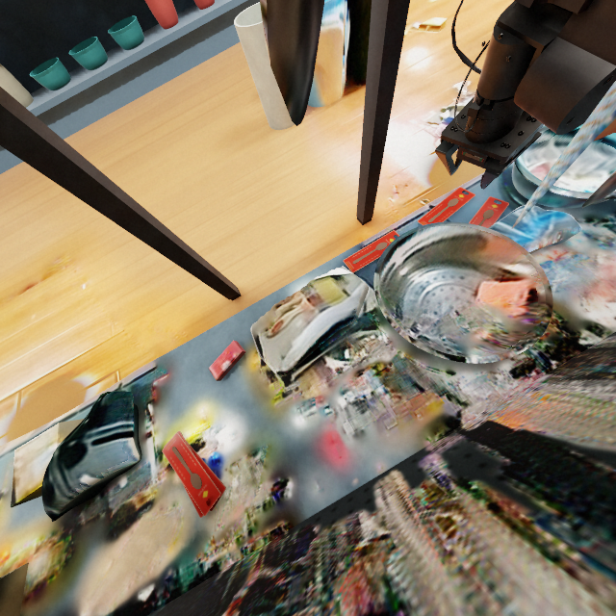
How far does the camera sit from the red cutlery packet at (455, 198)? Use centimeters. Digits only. 47.3
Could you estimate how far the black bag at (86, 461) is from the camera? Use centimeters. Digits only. 32.3
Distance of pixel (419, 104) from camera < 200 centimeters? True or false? True.
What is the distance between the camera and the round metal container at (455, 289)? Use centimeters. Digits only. 40.1
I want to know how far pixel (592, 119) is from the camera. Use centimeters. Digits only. 10.0
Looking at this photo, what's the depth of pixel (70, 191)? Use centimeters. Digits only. 28.9
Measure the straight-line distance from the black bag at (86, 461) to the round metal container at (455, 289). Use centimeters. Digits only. 75.1
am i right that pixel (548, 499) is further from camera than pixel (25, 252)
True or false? False.
